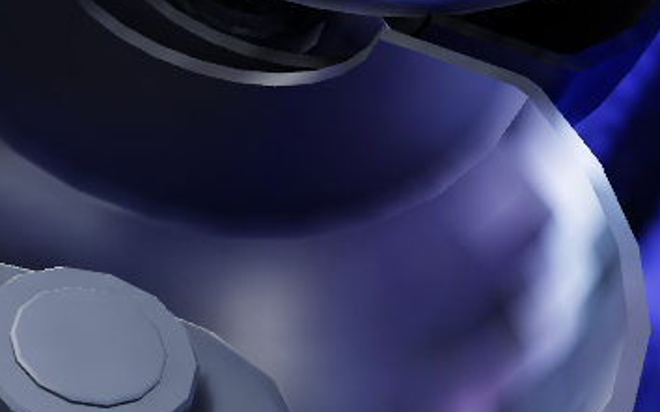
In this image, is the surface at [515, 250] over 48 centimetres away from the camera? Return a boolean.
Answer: False
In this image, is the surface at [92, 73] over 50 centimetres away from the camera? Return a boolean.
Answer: False
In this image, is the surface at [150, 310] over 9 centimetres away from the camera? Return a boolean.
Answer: True
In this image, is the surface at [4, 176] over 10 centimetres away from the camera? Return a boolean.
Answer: True
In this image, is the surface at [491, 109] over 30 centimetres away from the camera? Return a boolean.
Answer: False
